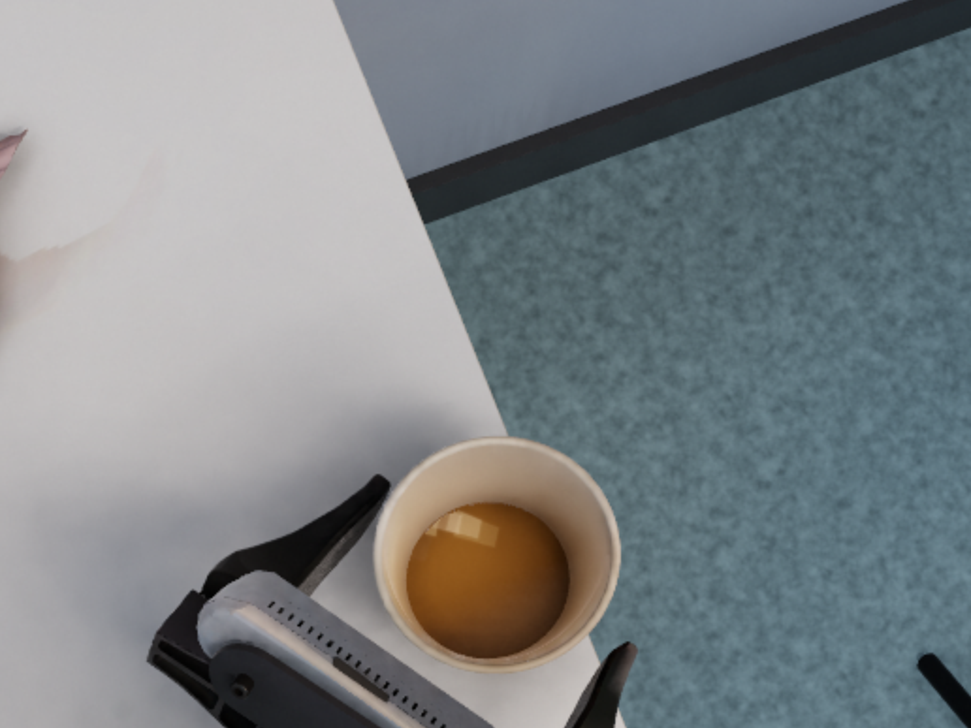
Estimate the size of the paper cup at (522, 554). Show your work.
Actual size ≈ 7.5 cm
Opposite edges: (373, 554), (620, 554)
Apparent size = 620 − 373 = 247 px
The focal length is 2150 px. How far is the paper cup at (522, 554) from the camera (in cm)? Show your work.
Depth = focal length × actual size / apparent size = 2150 × 7.5 / 247 = 65.3 cm
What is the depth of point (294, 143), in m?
0.76
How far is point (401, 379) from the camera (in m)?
0.75
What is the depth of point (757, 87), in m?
1.52
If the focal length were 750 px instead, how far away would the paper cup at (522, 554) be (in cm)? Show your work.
Depth = focal length × actual size / apparent size = 750 × 7.5 / 247 = 22.8 cm
